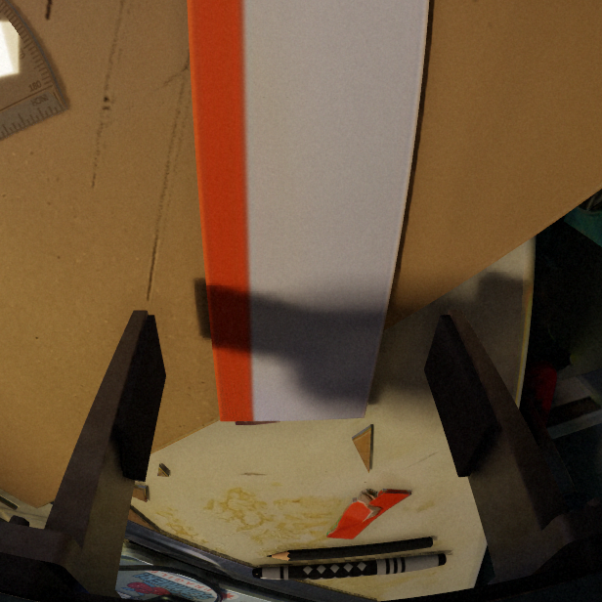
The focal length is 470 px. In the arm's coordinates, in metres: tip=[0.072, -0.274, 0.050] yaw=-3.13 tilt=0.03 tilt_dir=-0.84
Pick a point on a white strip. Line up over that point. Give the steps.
White strip: at (307, 28)
Spot straight below the gripper: (297, 307)
Gap right in the image ≈ 0.000 m
Gap up in the image ≈ 0.084 m
Image right, in the arm's axes = (cos(yaw), sin(yaw)) = (cos(-3.13), sin(-3.13)) = (-1.000, -0.012)
Image up, in the arm's axes = (-sin(yaw), cos(yaw)) = (0.012, -1.000)
Move = gap right * image right + gap up * image up = 0.000 * (-1.000, -0.012) + 0.084 * (0.012, -1.000) = (0.001, -0.084) m
Target = tip + move = (0.072, -0.274) + (0.001, -0.084) = (0.073, -0.358) m
Length of the move = sqrt(0.001^2 + (-0.084)^2) = 0.084 m
Lined up before moving (within 0.02 m)? 0.084 >= 0.02, so no
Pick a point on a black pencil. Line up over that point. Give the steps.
Black pencil: at (428, 543)
Spot straight below the gripper: (297, 307)
Gap right in the image ≈ 0.098 m
Gap up in the image ≈ -0.198 m
Image right, in the arm's axes = (cos(yaw), sin(yaw)) = (cos(-3.13), sin(-3.13)) = (-1.000, -0.012)
Image up, in the arm's axes = (-sin(yaw), cos(yaw)) = (0.012, -1.000)
Move = gap right * image right + gap up * image up = 0.098 * (-1.000, -0.012) + (-0.198) * (0.012, -1.000) = (-0.100, 0.197) m
Target = tip + move = (0.072, -0.274) + (-0.100, 0.197) = (-0.028, -0.077) m
Length of the move = sqrt((-0.100)^2 + 0.197^2) = 0.221 m
Lined up before moving (within 0.02 m)? 0.221 >= 0.02, so no
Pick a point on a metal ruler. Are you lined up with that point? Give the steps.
Metal ruler: at (237, 572)
Spot straight below the gripper: (297, 307)
Gap right in the image ≈ -0.030 m
Gap up in the image ≈ -0.249 m
Image right, in the arm's axes = (cos(yaw), sin(yaw)) = (cos(-3.13), sin(-3.13)) = (-1.000, -0.012)
Image up, in the arm's axes = (-sin(yaw), cos(yaw)) = (0.012, -1.000)
Move = gap right * image right + gap up * image up = -0.030 * (-1.000, -0.012) + (-0.249) * (0.012, -1.000) = (0.027, 0.249) m
Target = tip + move = (0.072, -0.274) + (0.027, 0.249) = (0.099, -0.025) m
Length of the move = sqrt(0.027^2 + 0.249^2) = 0.250 m
Lined up (within 0.02 m)? 0.250 >= 0.02, so no
